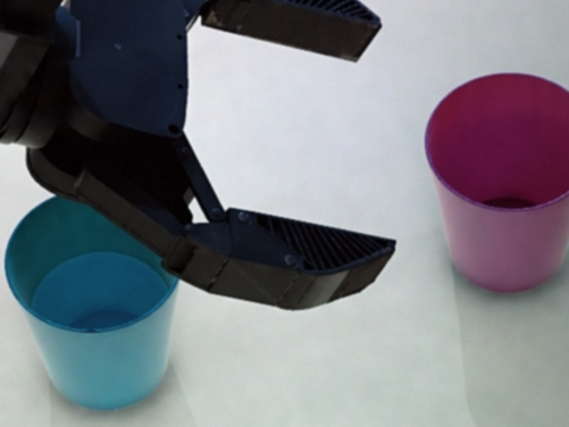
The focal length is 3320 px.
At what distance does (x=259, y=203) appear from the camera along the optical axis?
1.53 m

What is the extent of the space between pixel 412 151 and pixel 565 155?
0.09m

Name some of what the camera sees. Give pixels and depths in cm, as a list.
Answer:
- purple plastic cup (518, 225): 143.2 cm

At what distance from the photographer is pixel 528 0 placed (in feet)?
5.22

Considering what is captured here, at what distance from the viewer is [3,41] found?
1.26 metres

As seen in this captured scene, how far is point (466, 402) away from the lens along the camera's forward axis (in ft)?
4.79

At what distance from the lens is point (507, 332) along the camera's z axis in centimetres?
148.1

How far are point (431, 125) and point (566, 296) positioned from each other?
107 millimetres

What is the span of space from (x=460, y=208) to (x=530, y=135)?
0.233 feet

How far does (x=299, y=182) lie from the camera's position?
60.35 inches

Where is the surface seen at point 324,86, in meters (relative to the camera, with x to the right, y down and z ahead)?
(0.019, -0.060, 1.564)

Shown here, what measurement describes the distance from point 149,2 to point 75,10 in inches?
1.29

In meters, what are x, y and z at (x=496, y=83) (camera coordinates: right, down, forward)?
(0.094, -0.058, 1.466)

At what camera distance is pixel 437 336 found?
4.860 ft

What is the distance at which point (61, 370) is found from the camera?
4.716 ft

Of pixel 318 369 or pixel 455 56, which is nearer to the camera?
pixel 318 369

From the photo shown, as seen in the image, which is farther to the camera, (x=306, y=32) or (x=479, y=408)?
(x=479, y=408)
